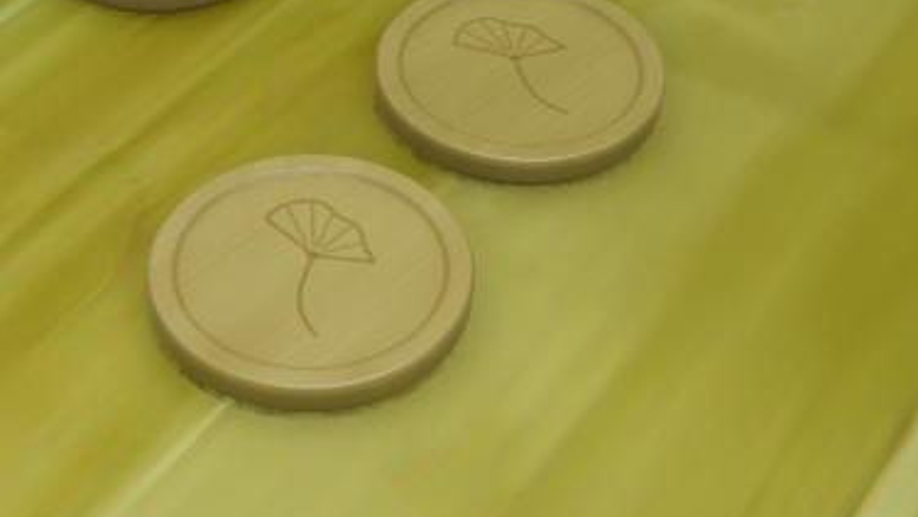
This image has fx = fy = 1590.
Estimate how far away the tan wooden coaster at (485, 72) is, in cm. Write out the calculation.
True size: about 7.6 cm
Edges: (375, 82), (665, 82)
Size in the image = 665 - 375 = 290 px
Distance = focal length * true size / size in the image = 1590 * 7.6 / 290 = 41.7 cm
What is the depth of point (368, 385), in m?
0.35
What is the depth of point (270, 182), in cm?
39.2
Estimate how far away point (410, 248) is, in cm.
37.7
